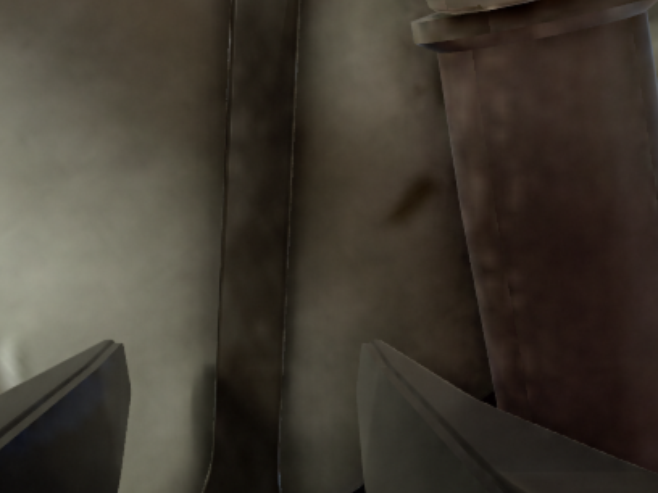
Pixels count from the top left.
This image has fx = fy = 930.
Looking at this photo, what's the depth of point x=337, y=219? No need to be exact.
0.16 m.

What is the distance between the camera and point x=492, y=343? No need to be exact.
0.14 m.

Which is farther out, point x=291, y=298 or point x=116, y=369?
Point x=291, y=298.

